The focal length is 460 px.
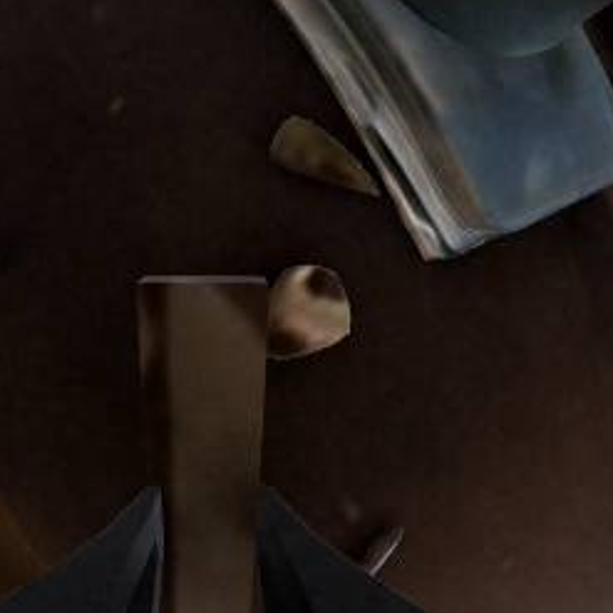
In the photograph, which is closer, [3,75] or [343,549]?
[3,75]

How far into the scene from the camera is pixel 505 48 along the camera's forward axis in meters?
0.11

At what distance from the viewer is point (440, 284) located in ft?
0.52

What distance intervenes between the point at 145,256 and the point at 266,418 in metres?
0.07

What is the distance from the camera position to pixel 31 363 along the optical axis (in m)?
0.13

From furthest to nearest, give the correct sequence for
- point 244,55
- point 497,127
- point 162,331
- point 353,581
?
point 244,55
point 497,127
point 162,331
point 353,581

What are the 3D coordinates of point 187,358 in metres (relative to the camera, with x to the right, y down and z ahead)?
(-0.025, 0.011, 0.095)

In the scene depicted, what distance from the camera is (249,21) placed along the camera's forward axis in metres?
0.14

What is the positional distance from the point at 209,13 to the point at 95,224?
0.08 meters

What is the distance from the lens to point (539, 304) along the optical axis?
0.553 ft

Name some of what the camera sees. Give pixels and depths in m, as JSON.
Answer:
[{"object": "wooden stick", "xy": [189, 346], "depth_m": 0.094}, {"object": "wood chip", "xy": [328, 160], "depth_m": 0.137}, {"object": "small cream brown chip", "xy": [308, 304], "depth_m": 0.129}]

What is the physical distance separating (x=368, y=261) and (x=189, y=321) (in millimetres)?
76

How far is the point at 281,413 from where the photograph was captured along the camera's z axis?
150 millimetres

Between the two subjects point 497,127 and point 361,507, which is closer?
point 497,127

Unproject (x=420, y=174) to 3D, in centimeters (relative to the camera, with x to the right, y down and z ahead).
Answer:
(3.9, -4.5, 14.7)

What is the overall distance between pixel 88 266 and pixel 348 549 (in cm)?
14.2

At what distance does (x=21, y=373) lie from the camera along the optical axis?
0.13m

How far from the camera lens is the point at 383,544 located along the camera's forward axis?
0.507 feet
